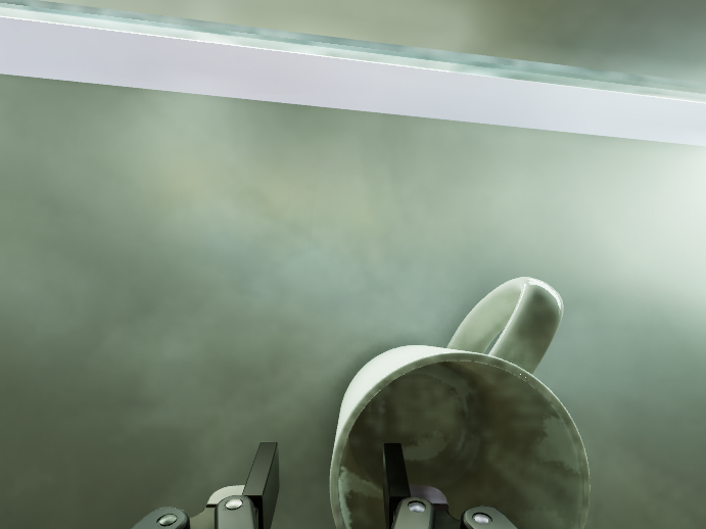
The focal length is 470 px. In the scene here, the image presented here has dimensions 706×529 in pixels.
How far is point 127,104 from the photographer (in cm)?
26.7

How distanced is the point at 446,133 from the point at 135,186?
0.180 m

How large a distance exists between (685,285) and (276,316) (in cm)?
23.3

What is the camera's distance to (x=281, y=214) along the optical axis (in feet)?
0.872

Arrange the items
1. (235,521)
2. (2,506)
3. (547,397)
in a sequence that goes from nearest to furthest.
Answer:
(235,521) < (547,397) < (2,506)

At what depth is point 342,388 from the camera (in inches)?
10.19

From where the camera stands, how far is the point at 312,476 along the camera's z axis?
25.4cm

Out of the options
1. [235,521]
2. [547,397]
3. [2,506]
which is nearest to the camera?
[235,521]

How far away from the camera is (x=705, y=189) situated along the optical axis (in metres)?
0.278

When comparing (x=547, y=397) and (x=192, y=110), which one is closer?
(x=547, y=397)

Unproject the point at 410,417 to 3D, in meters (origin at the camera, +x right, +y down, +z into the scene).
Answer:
(0.031, 0.082, 0.251)

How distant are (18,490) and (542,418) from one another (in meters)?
0.269

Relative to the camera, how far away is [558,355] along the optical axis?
0.872 feet

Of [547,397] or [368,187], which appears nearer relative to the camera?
[547,397]

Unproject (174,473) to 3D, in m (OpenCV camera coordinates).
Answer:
(-0.097, 0.114, 0.250)

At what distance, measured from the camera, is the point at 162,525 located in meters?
0.132

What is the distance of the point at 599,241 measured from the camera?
273 mm

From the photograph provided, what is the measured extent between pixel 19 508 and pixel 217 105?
0.804 ft

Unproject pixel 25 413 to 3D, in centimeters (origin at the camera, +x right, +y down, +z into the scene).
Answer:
(-17.9, 8.1, 25.0)

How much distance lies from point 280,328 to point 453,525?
145 mm

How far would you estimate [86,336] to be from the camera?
255mm

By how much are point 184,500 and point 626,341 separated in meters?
0.261

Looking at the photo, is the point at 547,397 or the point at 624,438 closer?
the point at 547,397
